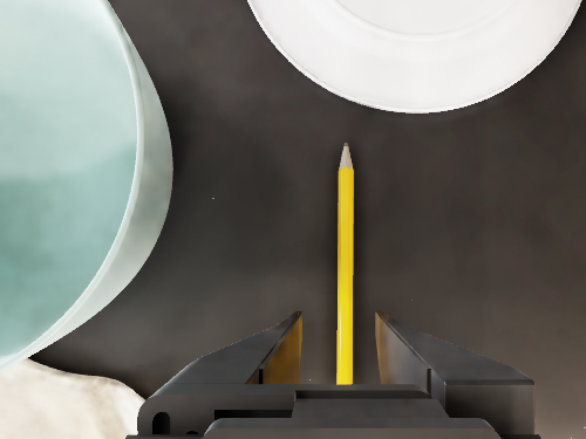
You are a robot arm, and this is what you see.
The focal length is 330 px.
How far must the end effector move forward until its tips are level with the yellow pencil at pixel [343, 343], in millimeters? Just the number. 16
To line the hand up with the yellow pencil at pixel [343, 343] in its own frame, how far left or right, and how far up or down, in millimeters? right 3; down 14
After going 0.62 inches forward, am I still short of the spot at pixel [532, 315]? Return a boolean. true
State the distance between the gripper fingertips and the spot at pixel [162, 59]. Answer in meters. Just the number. 0.167
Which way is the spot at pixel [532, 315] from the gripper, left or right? right
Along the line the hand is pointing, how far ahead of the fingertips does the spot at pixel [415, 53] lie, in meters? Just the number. 0.020
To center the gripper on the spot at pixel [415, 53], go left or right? right
